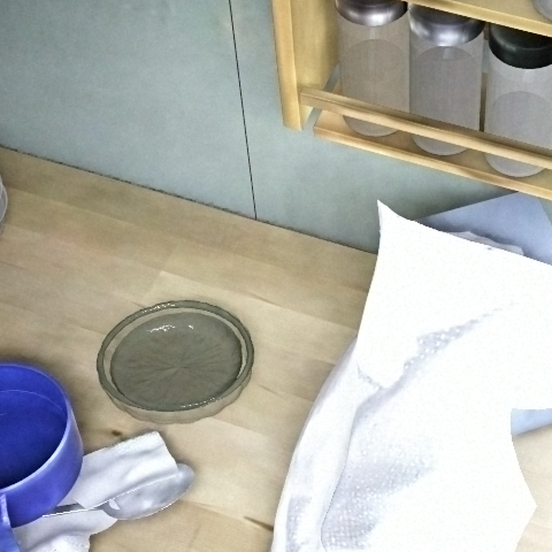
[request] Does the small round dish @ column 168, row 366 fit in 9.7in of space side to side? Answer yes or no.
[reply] Yes.
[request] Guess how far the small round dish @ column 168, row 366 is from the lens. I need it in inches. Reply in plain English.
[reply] 37.9in or so.
